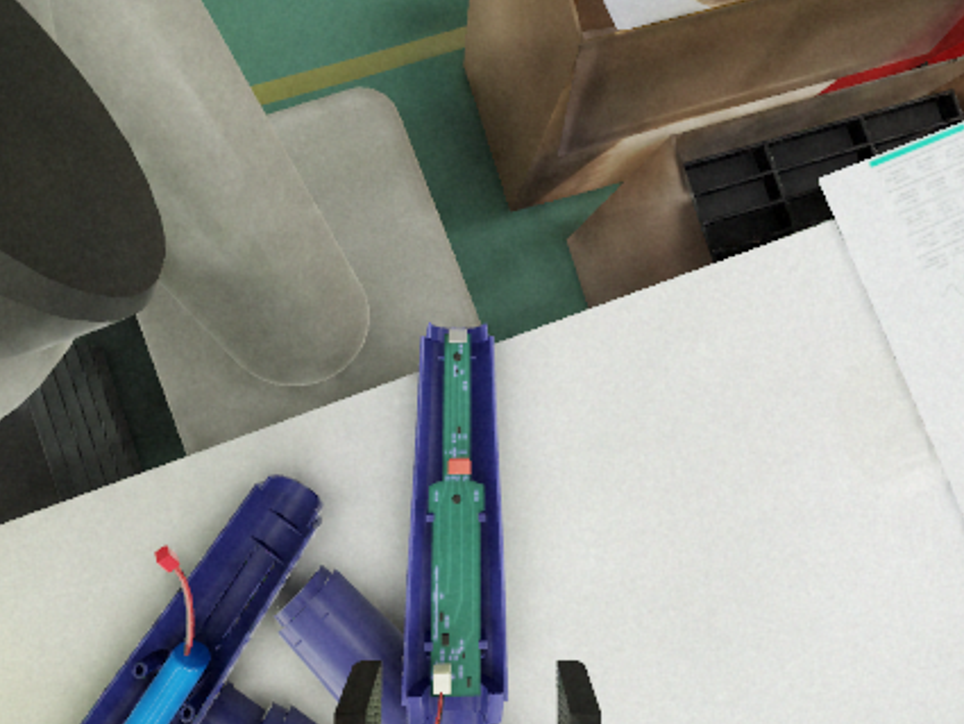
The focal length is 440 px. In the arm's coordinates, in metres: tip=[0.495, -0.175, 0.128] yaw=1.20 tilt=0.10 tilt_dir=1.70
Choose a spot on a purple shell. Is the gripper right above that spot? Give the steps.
Purple shell: at (461, 541)
Spot straight below the gripper: (459, 599)
Error right in the image ≈ 0.002 m
Error up in the image ≈ 0.021 m
Image right, in the arm's axes = (cos(yaw), sin(yaw)) = (cos(1.20), sin(1.20)) = (0.362, 0.932)
Image up, in the arm's axes = (-sin(yaw), cos(yaw)) = (-0.932, 0.362)
Move = error right × image right + error up × image up = 0.002 × (0.362, 0.932) + 0.021 × (-0.932, 0.362) = (-0.019, 0.009) m
Target = tip + move = (0.495, -0.175) + (-0.019, 0.009) = (0.476, -0.166) m
Length of the move = √((-0.019)² + 0.009²) = 0.021 m
Lined up (within 0.02 m)? 0.021 ≥ 0.02, so no
